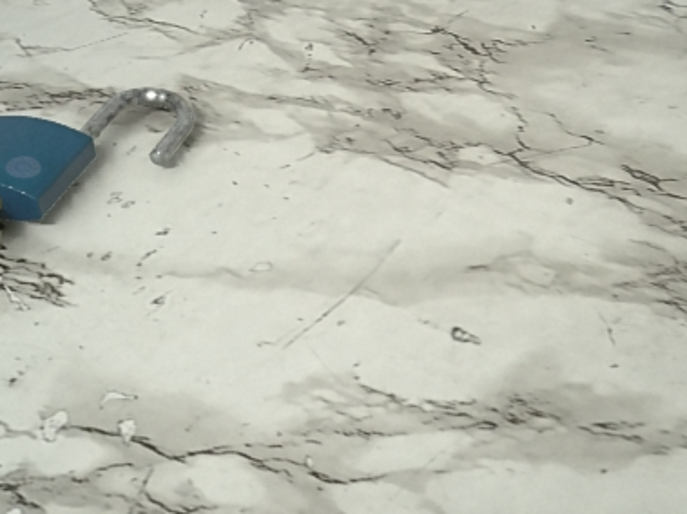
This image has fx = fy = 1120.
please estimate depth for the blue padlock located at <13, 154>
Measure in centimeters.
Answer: Roughly 34.9 cm.
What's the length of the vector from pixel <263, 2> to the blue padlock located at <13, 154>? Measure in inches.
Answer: Roughly 5.7 in.
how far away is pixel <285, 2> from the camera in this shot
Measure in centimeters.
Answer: Roughly 45.2 cm.
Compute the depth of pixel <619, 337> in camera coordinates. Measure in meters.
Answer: Roughly 0.295 m.
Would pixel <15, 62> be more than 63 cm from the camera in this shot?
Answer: No.
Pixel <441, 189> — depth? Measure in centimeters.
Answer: Roughly 35.0 cm.
